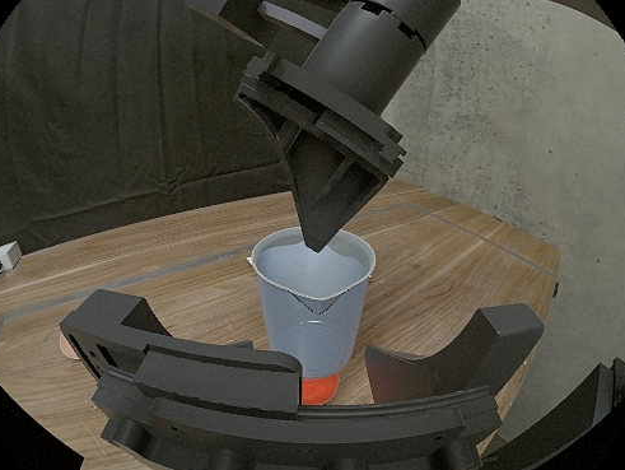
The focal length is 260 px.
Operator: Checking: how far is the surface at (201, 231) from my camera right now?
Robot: 52.2cm
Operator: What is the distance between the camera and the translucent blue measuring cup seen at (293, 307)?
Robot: 13.2cm
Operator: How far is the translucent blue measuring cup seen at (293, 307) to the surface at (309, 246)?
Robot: 6.4cm
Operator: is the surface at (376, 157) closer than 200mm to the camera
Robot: Yep
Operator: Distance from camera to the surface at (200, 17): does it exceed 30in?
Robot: Nope
